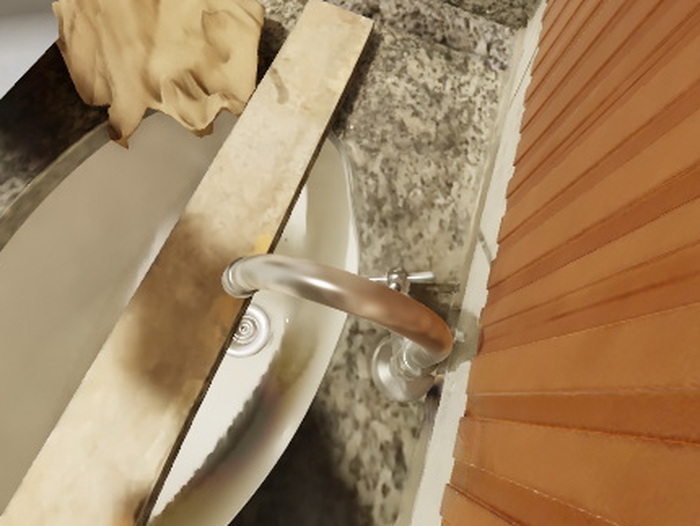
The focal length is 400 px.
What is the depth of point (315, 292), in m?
0.16
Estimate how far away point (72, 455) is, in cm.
23.9
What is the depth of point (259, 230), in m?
0.31
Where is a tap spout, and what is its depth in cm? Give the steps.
Location: (422, 326)
Edges: (232, 261), (452, 345)
Span in the image = sqrt((452 - 232)^2 + (345 - 261)^2) = 235 px
Real span: about 10.7 cm
Distance = focal length * real span / span in the image = 400 * 10.7 / 235 = 18.2 cm
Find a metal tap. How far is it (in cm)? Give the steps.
Location: (391, 370)
Edges: (376, 350), (428, 391)
Span in the image = sqrt((428 - 376)^2 + (391 - 350)^2) = 66 px
Real span: about 5.0 cm
Distance = focal length * real span / span in the image = 400 * 5.0 / 66 = 30.3 cm
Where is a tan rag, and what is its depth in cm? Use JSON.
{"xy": [116, 2], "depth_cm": 32.4}
